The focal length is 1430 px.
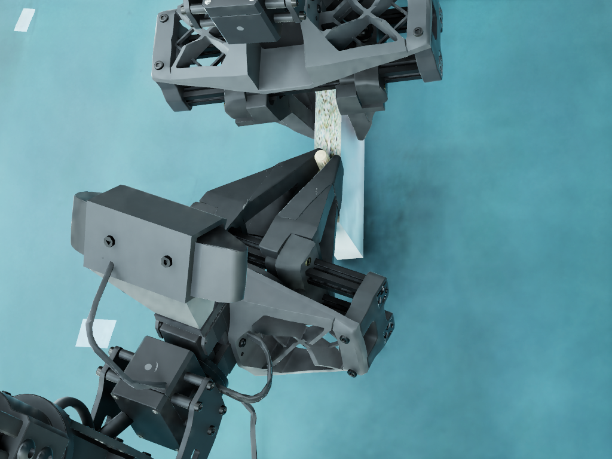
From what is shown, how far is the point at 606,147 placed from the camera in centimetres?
81.5

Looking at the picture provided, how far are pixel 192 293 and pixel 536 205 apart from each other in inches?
10.20

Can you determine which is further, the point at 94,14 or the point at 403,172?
the point at 94,14

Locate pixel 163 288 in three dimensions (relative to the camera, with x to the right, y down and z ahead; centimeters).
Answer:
(-6.3, 2.6, 63.6)

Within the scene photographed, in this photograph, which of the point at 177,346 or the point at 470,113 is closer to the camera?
the point at 177,346

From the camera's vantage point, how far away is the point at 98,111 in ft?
3.026

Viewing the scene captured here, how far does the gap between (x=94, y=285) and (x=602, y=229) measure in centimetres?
30.6

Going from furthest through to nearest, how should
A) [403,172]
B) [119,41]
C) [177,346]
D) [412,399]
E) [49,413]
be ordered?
[119,41] > [403,172] > [412,399] > [177,346] > [49,413]

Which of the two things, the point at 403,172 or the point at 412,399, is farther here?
the point at 403,172

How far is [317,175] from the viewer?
772 millimetres

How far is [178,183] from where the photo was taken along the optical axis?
2.904ft

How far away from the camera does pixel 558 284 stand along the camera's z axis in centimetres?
79.2

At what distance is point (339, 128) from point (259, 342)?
0.162 meters

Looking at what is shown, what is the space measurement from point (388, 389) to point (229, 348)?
0.119 meters

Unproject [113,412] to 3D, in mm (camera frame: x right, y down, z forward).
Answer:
(-95, 90, 708)

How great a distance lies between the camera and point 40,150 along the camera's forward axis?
924 millimetres

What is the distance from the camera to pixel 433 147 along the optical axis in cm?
84.6

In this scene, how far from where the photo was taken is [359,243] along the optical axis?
82.5 cm

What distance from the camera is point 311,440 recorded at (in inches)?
31.41

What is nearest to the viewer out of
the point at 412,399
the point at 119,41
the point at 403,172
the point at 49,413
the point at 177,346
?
the point at 49,413

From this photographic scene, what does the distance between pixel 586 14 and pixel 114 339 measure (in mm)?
341

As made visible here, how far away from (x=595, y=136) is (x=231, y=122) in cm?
22.4

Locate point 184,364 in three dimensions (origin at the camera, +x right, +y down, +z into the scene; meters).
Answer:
(-0.057, 0.064, 0.681)
